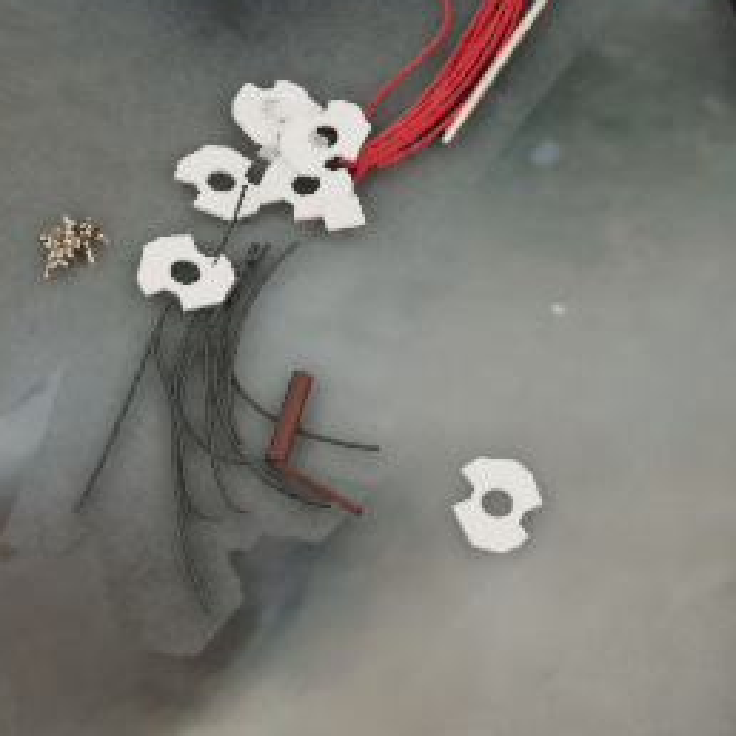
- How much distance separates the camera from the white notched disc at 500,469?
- 103.3 centimetres
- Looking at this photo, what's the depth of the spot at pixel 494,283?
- 108.2 centimetres
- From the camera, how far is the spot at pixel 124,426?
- 103.8 centimetres
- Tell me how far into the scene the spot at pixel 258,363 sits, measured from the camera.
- 105.6 centimetres
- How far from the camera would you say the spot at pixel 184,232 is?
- 108.7 centimetres
